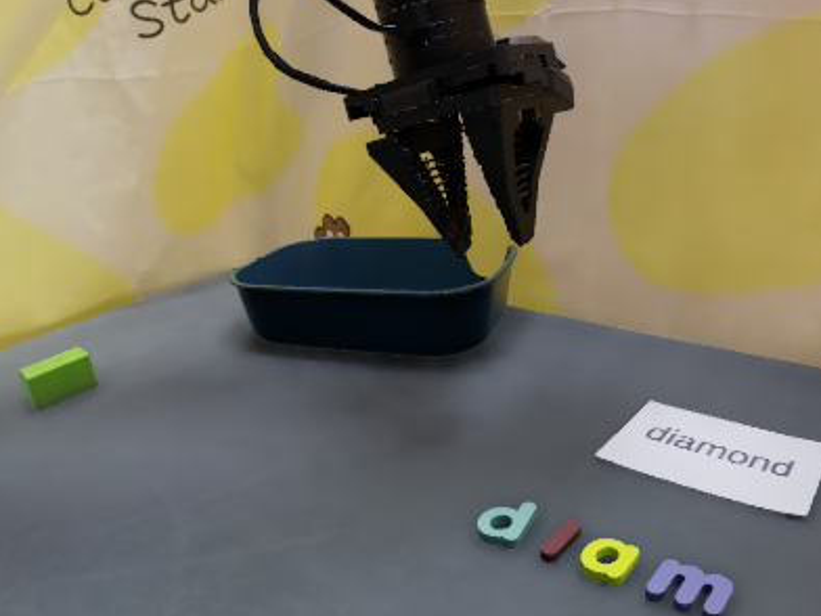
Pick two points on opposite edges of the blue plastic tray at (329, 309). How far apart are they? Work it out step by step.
Real span ≈ 24.1 cm
Edges: (230, 283), (506, 302)
Apparent span = √((506 − 230)² + (302 − 283)²) = 277 px
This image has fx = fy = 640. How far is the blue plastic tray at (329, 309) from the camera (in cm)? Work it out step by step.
Distance = focal length × real span ÷ apparent span = 640 × 24.1 ÷ 277 = 55.7 cm
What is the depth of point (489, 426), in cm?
41.3
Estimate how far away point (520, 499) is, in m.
0.335
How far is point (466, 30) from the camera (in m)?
0.297
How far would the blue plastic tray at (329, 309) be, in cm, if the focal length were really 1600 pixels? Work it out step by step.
Distance = focal length × real span ÷ apparent span = 1600 × 24.1 ÷ 277 = 139.2 cm
